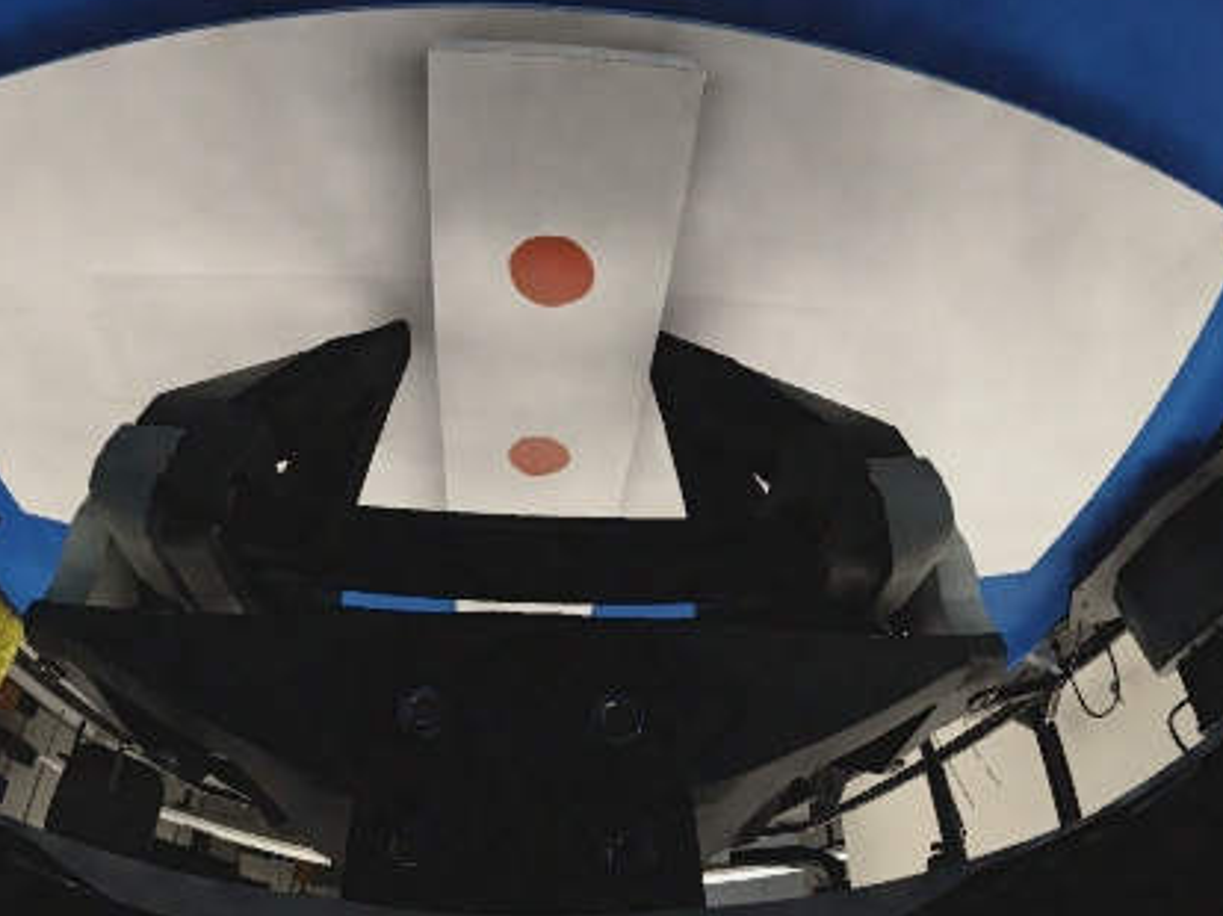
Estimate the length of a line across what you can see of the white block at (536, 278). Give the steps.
Physical span ≈ 5.4 cm
Edges: (431, 274), (667, 284)
Span in the image = √((667 - 431)² + (284 - 274)²) = 236 px
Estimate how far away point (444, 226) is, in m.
0.13
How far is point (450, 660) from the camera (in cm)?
4.9
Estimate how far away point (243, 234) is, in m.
0.15
